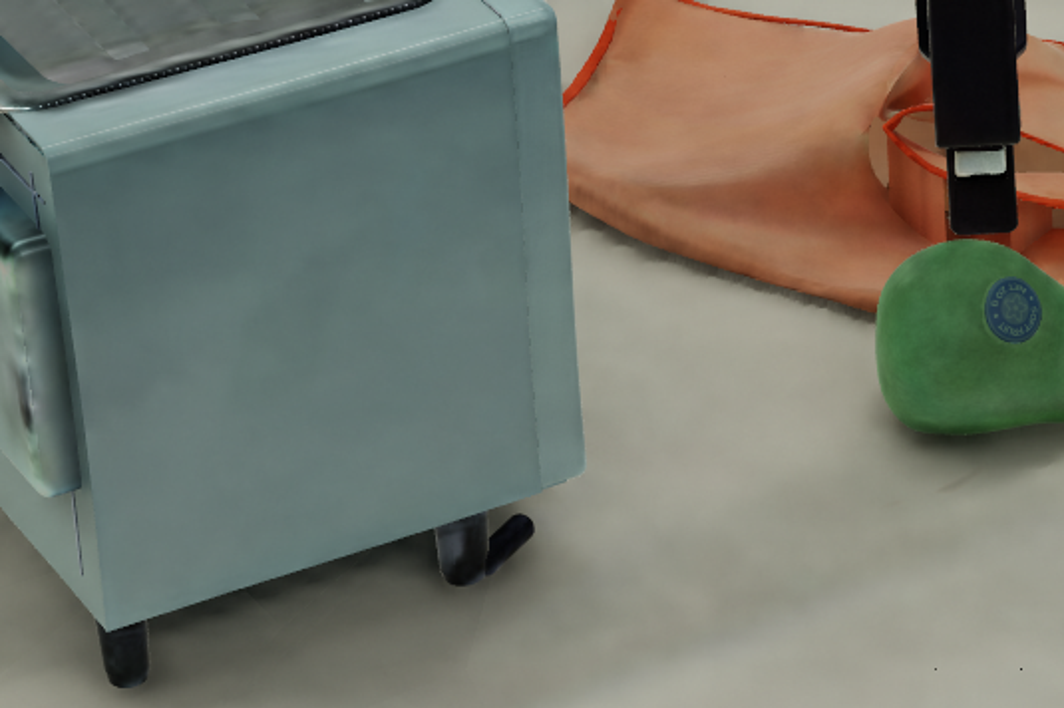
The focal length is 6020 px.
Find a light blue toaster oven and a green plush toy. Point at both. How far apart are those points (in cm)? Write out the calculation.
Light blue toaster oven: at (390, 187), depth ≈ 188.1 cm
Green plush toy: at (937, 327), depth ≈ 200.8 cm
Difference across the image ≈ 17.9 cm
Depth difference = 200.8 - 188.1 = 12.7 cm
Straight-line distance = √(difference across the image² + depth difference²) = √(17.9² + 12.7²) = 21.9 cm
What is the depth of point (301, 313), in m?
1.886
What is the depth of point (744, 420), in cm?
205.7
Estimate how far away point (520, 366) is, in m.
1.940
